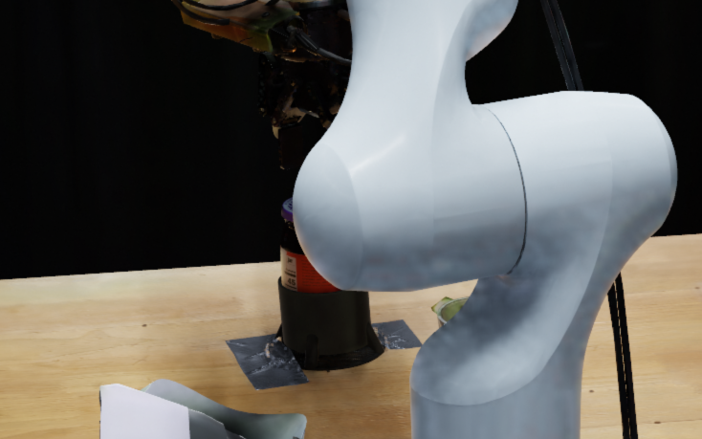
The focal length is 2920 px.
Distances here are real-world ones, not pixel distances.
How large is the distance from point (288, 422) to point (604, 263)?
323 millimetres

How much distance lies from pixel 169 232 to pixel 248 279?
0.299 metres

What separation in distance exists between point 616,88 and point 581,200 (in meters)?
1.263

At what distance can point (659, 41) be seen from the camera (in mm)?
3072

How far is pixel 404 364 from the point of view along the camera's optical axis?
101.07 inches

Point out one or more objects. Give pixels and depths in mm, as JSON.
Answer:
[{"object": "black jar holder", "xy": [322, 322], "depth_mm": 2562}]

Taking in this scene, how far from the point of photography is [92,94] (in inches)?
119.22

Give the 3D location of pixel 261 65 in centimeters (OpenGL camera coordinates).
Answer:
(-7.9, 13.6, -257.2)

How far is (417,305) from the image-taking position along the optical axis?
2.704m

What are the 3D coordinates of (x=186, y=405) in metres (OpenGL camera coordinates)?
(-0.116, -0.130, -2.054)

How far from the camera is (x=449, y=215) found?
179.1 centimetres

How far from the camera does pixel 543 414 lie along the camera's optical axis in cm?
185.6

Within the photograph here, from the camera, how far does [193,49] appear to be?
2993 millimetres

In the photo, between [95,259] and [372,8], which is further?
[95,259]

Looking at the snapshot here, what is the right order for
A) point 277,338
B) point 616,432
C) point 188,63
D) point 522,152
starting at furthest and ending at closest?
point 188,63
point 277,338
point 616,432
point 522,152

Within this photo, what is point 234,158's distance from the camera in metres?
3.038

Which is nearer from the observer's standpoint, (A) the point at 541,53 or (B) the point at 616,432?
(B) the point at 616,432

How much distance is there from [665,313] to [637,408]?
22.4cm
